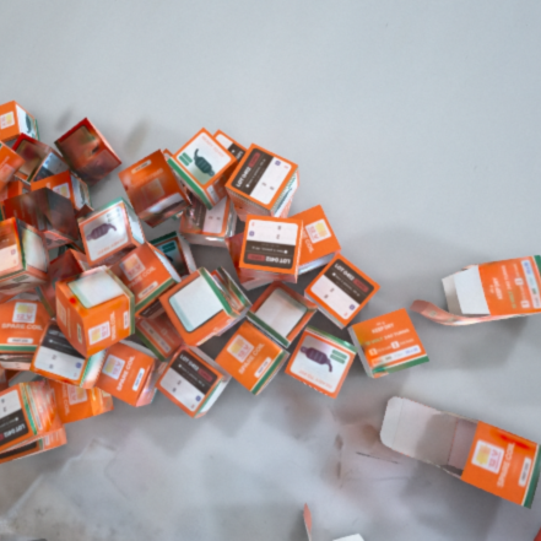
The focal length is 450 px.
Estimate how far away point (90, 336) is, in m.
0.367
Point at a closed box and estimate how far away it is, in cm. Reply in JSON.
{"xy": [1, 270], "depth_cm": 37.9}
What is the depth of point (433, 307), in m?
0.392
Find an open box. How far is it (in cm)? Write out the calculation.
Location: (487, 303)
Endpoints: (475, 264), (484, 321)
Size in the image = sqrt((484 - 475)^2 + (321 - 264)^2) = 58 px
Physical size: about 4.9 cm
Depth = focal length * physical size / size in the image = 450 * 4.9 / 58 = 38.0 cm
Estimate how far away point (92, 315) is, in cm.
35.7
